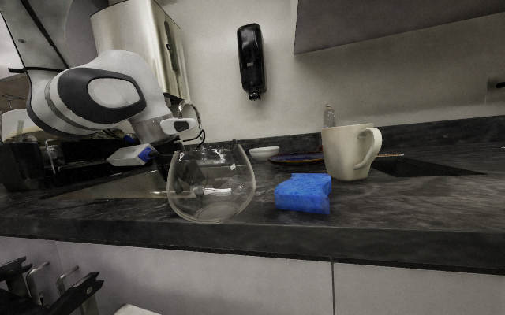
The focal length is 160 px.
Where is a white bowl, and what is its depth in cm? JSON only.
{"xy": [263, 151], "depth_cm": 64.4}
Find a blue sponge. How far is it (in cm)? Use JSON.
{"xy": [292, 191], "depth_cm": 22.0}
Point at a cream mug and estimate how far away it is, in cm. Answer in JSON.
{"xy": [354, 153], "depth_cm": 29.2}
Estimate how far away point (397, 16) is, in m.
0.515
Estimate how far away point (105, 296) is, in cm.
28.0
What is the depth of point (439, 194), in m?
0.219
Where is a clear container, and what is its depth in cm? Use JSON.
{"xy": [204, 174], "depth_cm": 16.8}
